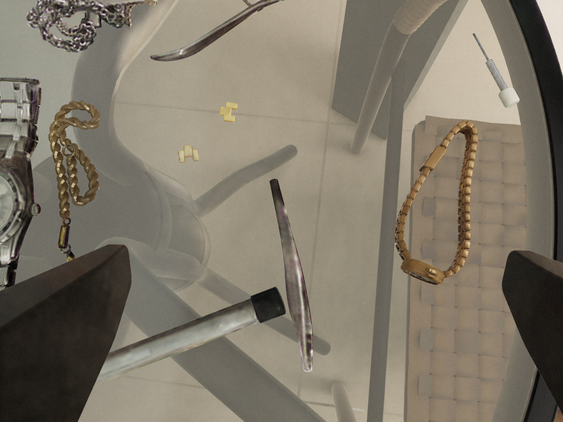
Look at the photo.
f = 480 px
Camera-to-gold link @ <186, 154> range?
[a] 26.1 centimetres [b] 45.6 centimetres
[a]
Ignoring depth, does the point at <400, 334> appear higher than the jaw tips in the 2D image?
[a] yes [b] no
[b]
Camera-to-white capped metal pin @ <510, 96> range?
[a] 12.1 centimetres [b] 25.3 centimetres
[b]
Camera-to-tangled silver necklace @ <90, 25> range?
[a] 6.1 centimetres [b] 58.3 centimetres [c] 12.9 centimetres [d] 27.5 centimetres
[d]
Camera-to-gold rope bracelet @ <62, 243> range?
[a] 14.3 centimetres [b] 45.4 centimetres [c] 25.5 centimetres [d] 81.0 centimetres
[c]
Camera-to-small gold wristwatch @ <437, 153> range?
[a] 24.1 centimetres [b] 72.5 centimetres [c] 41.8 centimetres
[a]
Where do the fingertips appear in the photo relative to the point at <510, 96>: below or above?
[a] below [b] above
[a]
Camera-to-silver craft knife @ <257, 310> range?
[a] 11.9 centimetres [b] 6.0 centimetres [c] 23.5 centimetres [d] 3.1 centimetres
[c]
